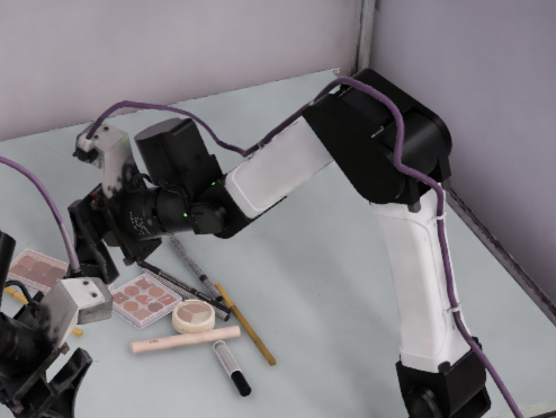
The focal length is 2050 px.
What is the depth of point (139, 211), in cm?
228.7
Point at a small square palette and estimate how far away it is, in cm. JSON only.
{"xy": [145, 302], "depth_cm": 241.9}
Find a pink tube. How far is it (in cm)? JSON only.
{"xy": [186, 337], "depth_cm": 237.0}
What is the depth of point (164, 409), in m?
2.293
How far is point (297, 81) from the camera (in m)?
2.808
